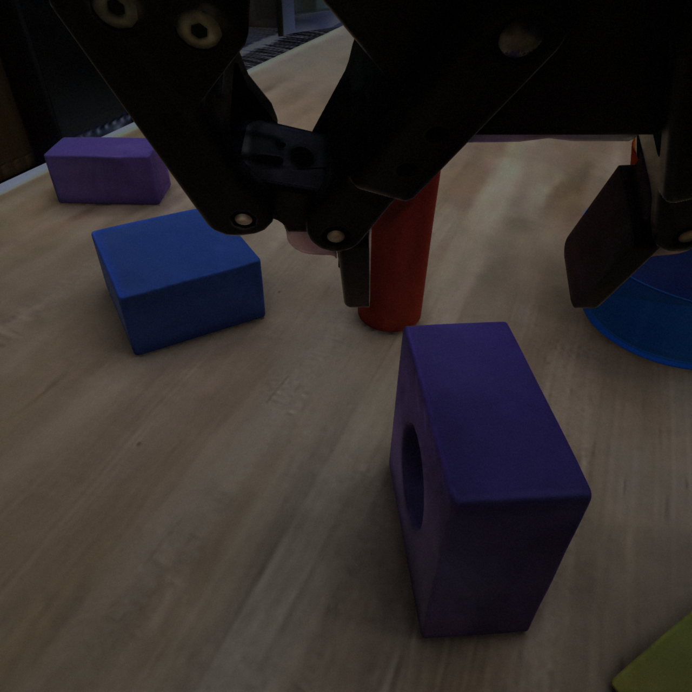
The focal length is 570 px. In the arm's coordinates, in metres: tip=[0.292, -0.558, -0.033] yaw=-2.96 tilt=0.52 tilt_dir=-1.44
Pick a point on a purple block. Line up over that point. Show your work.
Purple block: pixel (488, 434)
Spot straight below the gripper: (450, 354)
Offset right in the image ≈ 0.006 m
Offset up in the image ≈ -0.035 m
Image right, in the arm's axes = (cos(yaw), sin(yaw)) = (cos(-2.96), sin(-2.96)) = (-0.984, -0.181)
Image up, in the arm's axes = (-sin(yaw), cos(yaw)) = (0.181, -0.984)
Move = offset right · image right + offset up · image up = 0.006 · (-0.984, -0.181) + (-0.035) · (0.181, -0.984) = (-0.012, 0.033) m
Target = tip + move = (0.292, -0.558) + (-0.012, 0.033) = (0.280, -0.525) m
Distance to move = √((-0.012)² + 0.033²) = 0.035 m
Lined up already (within 0.02 m)? 0.035 ≥ 0.02, so no
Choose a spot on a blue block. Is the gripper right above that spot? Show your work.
Blue block: pixel (197, 284)
Spot straight below the gripper: (450, 354)
Offset right in the image ≈ -0.110 m
Offset up in the image ≈ 0.103 m
Image right, in the arm's axes = (cos(yaw), sin(yaw)) = (cos(-2.96), sin(-2.96)) = (-0.984, -0.181)
Image up, in the arm's axes = (-sin(yaw), cos(yaw)) = (0.181, -0.984)
Move = offset right · image right + offset up · image up = -0.110 · (-0.984, -0.181) + 0.103 · (0.181, -0.984) = (0.127, -0.081) m
Target = tip + move = (0.292, -0.558) + (0.127, -0.081) = (0.419, -0.639) m
Distance to move = √(0.127² + (-0.081)²) = 0.151 m
Lined up (within 0.02 m)? 0.151 ≥ 0.02, so no
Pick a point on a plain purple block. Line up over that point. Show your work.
Plain purple block: pixel (130, 179)
Spot straight below the gripper: (450, 354)
Offset right in the image ≈ -0.194 m
Offset up in the image ≈ 0.259 m
Image right, in the arm's axes = (cos(yaw), sin(yaw)) = (cos(-2.96), sin(-2.96)) = (-0.984, -0.181)
Image up, in the arm's axes = (-sin(yaw), cos(yaw)) = (0.181, -0.984)
Move = offset right · image right + offset up · image up = -0.194 · (-0.984, -0.181) + 0.259 · (0.181, -0.984) = (0.238, -0.220) m
Target = tip + move = (0.292, -0.558) + (0.238, -0.220) = (0.530, -0.778) m
Distance to move = √(0.238² + (-0.220)²) = 0.324 m
Lined up already (within 0.02 m)? 0.324 ≥ 0.02, so no
